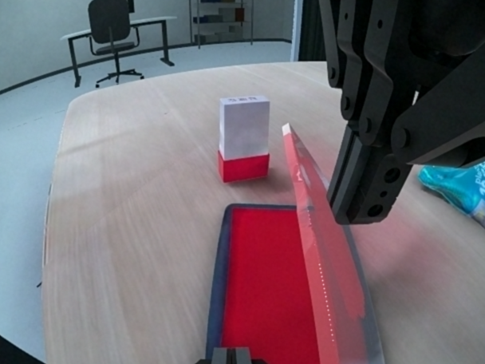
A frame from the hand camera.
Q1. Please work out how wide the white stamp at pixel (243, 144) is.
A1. 3.7 centimetres

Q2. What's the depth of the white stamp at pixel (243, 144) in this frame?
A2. 19.6 centimetres

